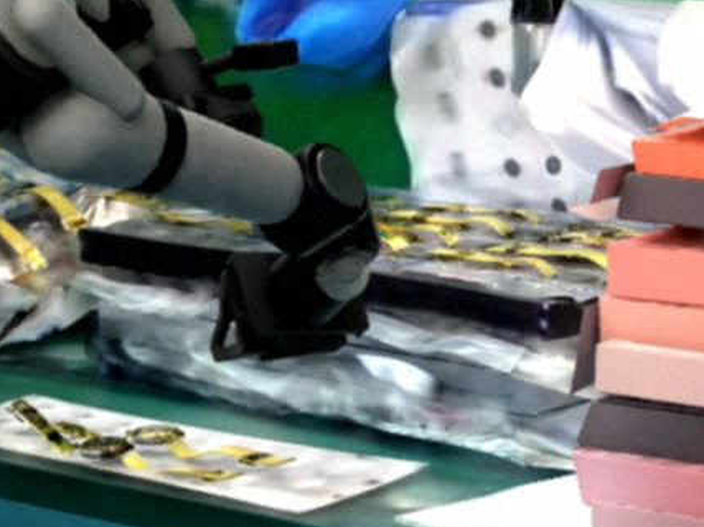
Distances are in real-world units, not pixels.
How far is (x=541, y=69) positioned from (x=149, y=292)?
411 mm

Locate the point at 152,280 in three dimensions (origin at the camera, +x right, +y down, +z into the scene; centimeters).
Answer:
(-16.9, 1.5, 275.2)

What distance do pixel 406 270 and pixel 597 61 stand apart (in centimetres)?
28.2

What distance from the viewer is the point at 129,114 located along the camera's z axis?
6.711 ft

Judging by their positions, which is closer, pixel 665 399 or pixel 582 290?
pixel 665 399

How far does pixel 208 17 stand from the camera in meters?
3.152

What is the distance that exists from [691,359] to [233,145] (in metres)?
0.330

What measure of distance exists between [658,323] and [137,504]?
47.6 centimetres

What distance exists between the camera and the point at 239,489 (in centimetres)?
239.8

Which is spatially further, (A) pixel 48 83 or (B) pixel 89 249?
(B) pixel 89 249

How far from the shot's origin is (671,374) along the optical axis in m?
2.114

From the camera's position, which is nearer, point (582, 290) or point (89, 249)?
point (582, 290)

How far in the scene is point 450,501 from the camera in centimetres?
239.3

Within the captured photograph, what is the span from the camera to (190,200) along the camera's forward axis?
2.128 metres

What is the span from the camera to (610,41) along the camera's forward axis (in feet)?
9.301

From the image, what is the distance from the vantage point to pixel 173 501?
7.857 feet

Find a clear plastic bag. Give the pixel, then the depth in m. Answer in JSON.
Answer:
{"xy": [436, 404], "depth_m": 2.547}

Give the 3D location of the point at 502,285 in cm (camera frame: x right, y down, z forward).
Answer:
(11.8, 1.8, 256.1)
